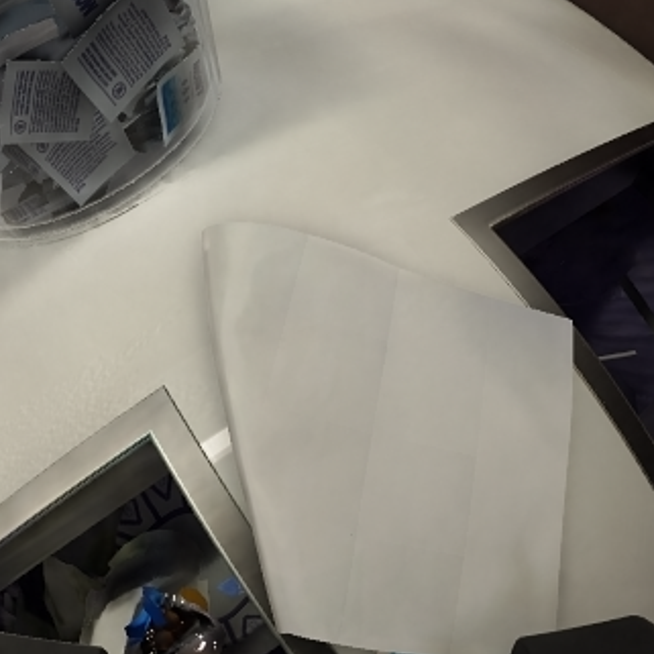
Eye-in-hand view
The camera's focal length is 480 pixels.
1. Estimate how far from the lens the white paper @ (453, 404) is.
21.6 centimeters.
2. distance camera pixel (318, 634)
15.5 centimeters.
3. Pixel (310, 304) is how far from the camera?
22.7 centimeters.
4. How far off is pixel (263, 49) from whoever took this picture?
33.8 centimeters.
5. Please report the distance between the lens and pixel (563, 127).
31.5 centimeters.
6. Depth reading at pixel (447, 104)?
31.4 centimeters.
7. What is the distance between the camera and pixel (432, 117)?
30.6 centimeters.
